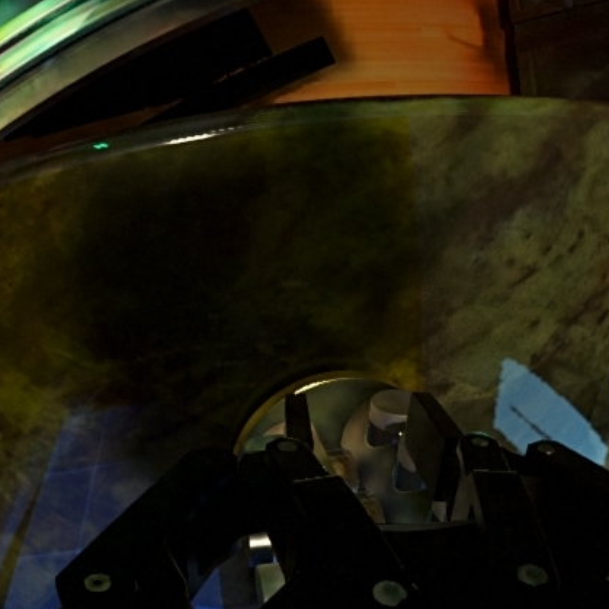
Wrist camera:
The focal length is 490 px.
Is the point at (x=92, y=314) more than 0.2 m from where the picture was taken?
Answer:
yes
